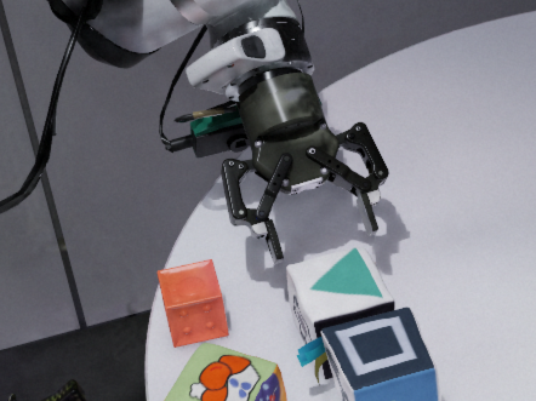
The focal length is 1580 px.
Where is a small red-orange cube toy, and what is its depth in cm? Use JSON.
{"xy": [199, 307], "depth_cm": 145.8}
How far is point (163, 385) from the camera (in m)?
1.451
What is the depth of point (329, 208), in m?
1.596
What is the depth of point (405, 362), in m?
1.318
